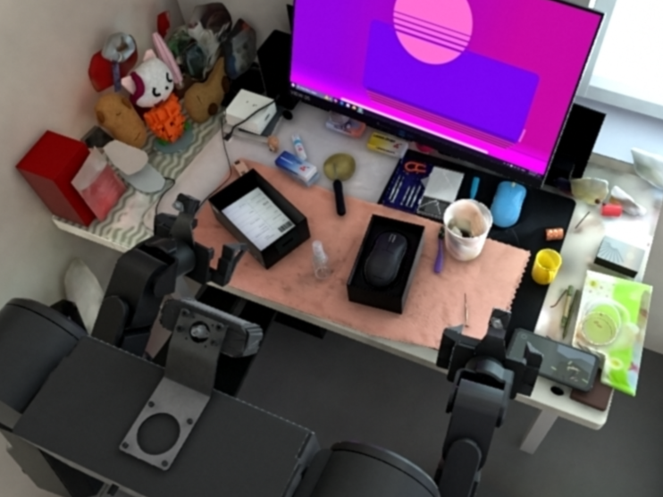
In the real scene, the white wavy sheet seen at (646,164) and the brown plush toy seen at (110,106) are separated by 1.1 metres, point to point.
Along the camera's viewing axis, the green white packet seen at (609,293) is 1.2 metres out.
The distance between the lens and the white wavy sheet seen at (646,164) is 1.3 metres.
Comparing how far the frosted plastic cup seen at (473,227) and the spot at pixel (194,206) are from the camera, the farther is the frosted plastic cup seen at (473,227).
